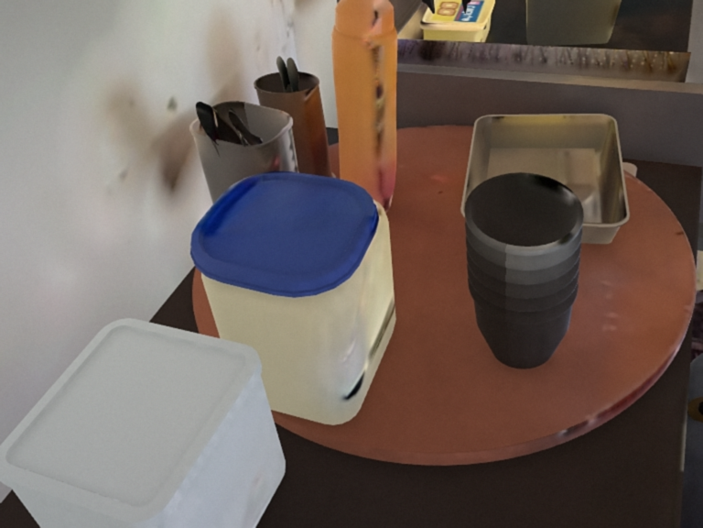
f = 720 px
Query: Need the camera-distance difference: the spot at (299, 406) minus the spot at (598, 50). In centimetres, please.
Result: -30.8
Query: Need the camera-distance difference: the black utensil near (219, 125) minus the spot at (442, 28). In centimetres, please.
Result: -31.5
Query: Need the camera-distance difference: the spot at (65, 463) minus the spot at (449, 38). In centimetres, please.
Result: -57.7
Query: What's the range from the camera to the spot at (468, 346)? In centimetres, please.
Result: 76.1
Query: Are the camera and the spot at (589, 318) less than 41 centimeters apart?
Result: no
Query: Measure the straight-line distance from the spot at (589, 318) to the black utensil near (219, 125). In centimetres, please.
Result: 45.5
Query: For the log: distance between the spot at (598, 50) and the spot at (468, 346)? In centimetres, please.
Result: 50.1
